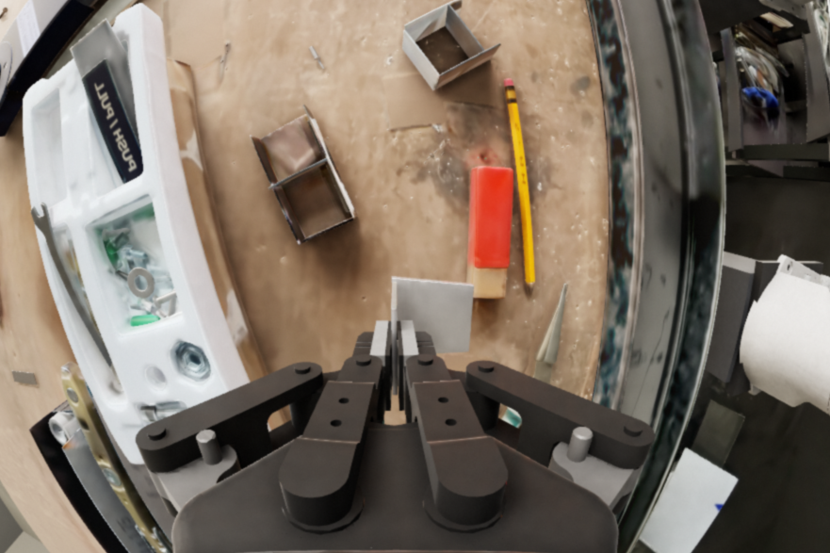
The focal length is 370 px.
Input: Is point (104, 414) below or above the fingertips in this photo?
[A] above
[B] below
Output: B
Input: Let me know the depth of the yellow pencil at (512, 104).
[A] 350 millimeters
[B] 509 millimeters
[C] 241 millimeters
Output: C
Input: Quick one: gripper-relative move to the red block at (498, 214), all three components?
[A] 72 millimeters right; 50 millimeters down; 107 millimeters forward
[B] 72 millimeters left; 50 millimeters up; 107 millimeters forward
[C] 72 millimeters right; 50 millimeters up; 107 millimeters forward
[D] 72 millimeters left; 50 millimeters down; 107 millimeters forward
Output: C
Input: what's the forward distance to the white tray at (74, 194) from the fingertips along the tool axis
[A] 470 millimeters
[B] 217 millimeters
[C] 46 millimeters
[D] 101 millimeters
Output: C
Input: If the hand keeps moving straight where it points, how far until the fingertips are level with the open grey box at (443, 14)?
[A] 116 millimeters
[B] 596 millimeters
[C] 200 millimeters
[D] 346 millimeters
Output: A
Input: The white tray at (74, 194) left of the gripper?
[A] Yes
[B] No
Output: A
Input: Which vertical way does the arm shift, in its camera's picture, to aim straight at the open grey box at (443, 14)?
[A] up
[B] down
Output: A
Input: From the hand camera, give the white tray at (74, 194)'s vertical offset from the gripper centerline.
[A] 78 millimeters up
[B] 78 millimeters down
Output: A
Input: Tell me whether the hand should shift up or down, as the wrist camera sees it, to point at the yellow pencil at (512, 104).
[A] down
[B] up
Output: B
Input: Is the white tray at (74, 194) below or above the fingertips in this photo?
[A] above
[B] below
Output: A
